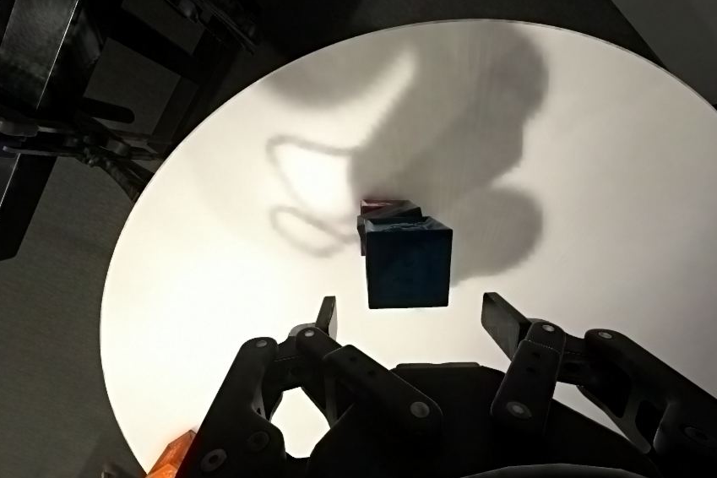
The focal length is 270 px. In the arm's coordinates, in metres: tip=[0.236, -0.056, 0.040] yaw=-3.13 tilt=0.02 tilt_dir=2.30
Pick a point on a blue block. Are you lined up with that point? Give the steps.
Blue block: pixel (405, 268)
Spot straight below the gripper: (403, 291)
Error right in the picture ≈ 0.001 m
Error up in the picture ≈ 0.016 m
Picture right, in the arm's axes = (cos(yaw), sin(yaw)) = (cos(-3.13), sin(-3.13)) = (-1.000, -0.012)
Picture up, in the arm's axes = (-sin(yaw), cos(yaw)) = (0.012, -1.000)
Move = error right * picture right + error up * picture up = 0.001 * (-1.000, -0.012) + 0.016 * (0.012, -1.000) = (-0.001, -0.016) m
New position = tip + move = (0.236, -0.056) + (-0.001, -0.016) = (0.235, -0.072) m
Length of the move = sqrt((-0.001)^2 + (-0.016)^2) = 0.016 m
Lined up (within 0.02 m)? 0.016 < 0.02, so yes
